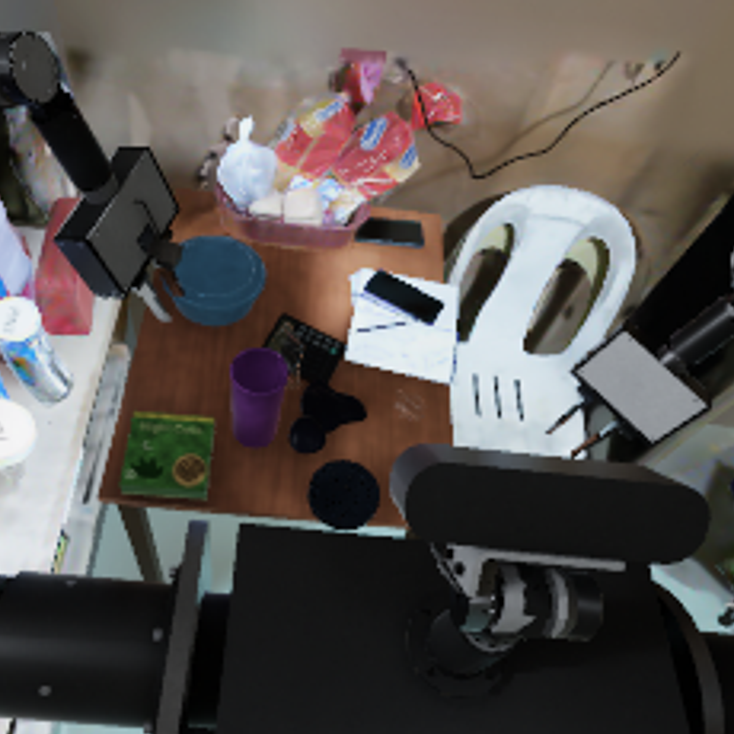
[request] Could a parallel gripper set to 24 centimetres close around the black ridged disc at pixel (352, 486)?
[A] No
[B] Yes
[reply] [B] Yes
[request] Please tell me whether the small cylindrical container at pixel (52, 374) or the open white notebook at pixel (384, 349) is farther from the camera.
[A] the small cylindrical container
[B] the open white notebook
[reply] [B] the open white notebook
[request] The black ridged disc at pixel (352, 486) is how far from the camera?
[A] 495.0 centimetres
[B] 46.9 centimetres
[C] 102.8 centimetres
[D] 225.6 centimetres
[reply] [C] 102.8 centimetres
